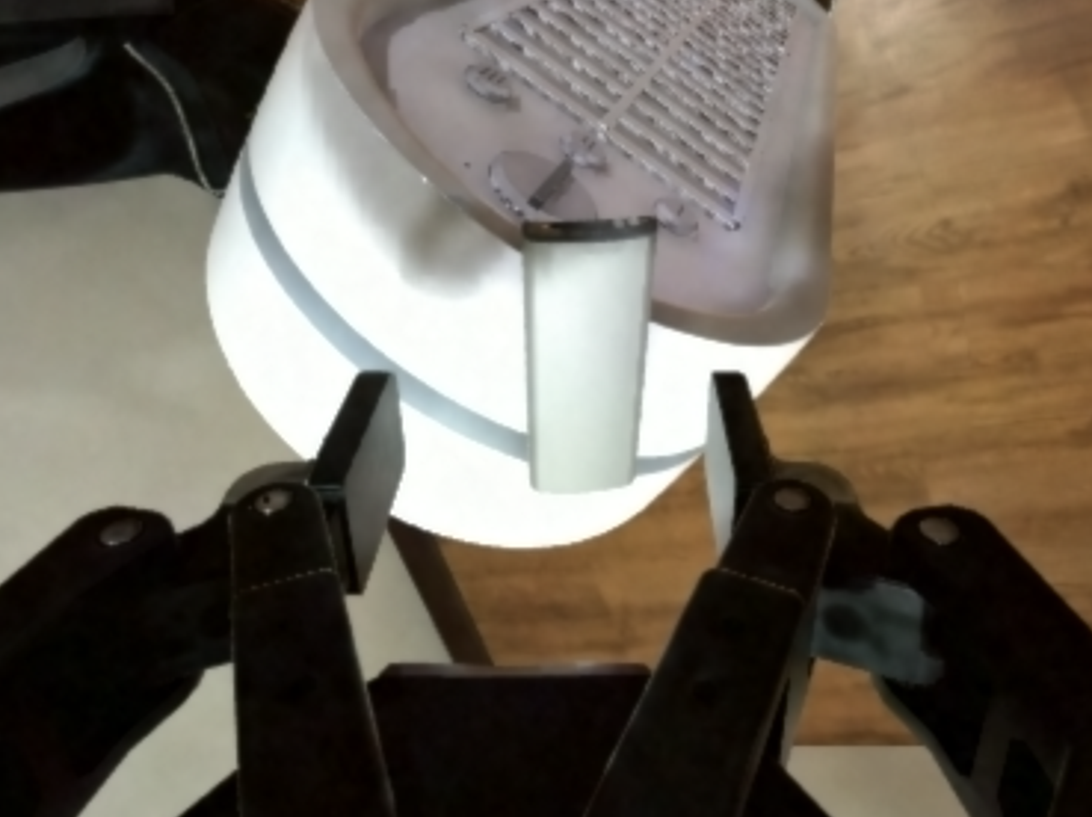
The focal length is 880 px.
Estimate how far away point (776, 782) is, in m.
0.085
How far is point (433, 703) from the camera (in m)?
0.093
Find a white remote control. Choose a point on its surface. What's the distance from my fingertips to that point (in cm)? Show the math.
Where the fingertips would meet: pixel (550, 406), depth ≈ 16.9 cm
White remote control: pixel (575, 409), depth ≈ 23.3 cm
Forward = object depth − fingertip depth = 23.3 − 16.9 = 6.4 cm
Right of the fingertips ≈ 0.3 cm
Down from the fingertips ≈ 0.9 cm
Distance = √(forward² + right² + down²) = √(6.4² + 0.3² + 0.9²) = 6.5 cm
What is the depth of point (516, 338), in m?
0.230
